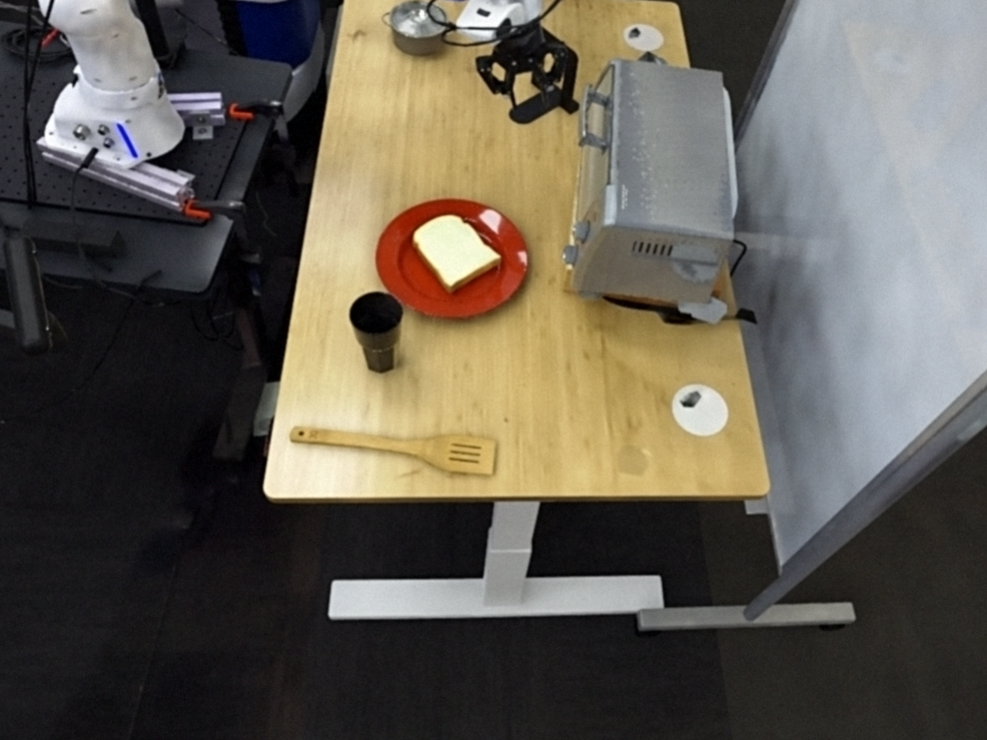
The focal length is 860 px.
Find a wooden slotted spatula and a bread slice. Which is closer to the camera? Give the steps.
Wooden slotted spatula: at (438, 456), depth ≈ 127.1 cm
Bread slice: at (459, 256), depth ≈ 146.7 cm
Compare the depths: 127.1 < 146.7
Closer: wooden slotted spatula
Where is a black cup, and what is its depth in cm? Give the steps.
Position in the image: (376, 314)
Edge pixels: (353, 332), (402, 332)
Size in the image = 402 − 353 = 49 px
Physical size ≈ 7.0 cm
Depth = focal length × physical size / size in the image = 860 × 7.0 / 49 = 122.9 cm
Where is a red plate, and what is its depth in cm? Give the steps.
Position in the image: (420, 295)
Edge pixels: (375, 258), (528, 258)
Size in the image = 528 − 375 = 153 px
Physical size ≈ 25.7 cm
Depth = focal length × physical size / size in the image = 860 × 25.7 / 153 = 144.5 cm
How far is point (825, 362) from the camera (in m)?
1.610
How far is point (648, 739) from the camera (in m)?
1.828
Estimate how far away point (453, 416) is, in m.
1.321
